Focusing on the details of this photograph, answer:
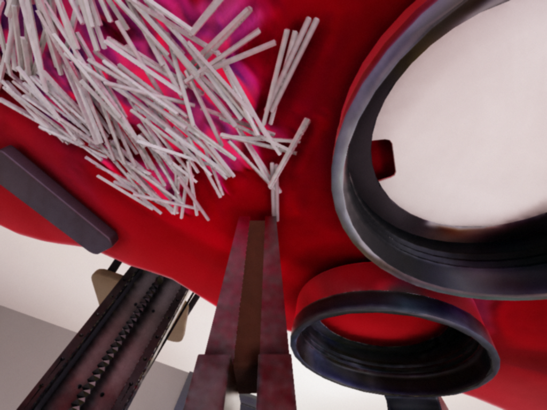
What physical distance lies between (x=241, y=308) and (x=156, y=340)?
0.540m

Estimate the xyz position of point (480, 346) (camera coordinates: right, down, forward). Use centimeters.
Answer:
(7.4, 5.1, 9.4)

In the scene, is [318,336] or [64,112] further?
[318,336]

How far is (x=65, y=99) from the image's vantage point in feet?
0.258

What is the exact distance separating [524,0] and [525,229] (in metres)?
0.056

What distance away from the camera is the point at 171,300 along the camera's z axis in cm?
59.7

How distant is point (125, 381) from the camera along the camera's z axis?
472 mm

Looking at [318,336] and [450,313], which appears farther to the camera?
[318,336]

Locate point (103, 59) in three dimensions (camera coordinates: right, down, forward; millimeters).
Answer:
(-47, -40, 73)

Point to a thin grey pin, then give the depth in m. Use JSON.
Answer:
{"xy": [297, 44], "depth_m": 0.059}

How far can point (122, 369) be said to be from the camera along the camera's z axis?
0.482 metres

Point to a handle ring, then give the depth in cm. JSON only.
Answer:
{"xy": [430, 360], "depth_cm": 11.9}

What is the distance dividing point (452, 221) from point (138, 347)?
1.982ft

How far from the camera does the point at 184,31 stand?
0.064m

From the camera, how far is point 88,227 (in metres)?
0.114

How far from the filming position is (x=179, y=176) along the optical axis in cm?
8.5

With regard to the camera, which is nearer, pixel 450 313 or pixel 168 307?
pixel 450 313

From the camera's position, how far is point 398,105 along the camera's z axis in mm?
62

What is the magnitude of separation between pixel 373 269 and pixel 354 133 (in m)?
0.050

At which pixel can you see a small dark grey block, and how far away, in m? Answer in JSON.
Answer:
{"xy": [14, 166], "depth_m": 0.100}
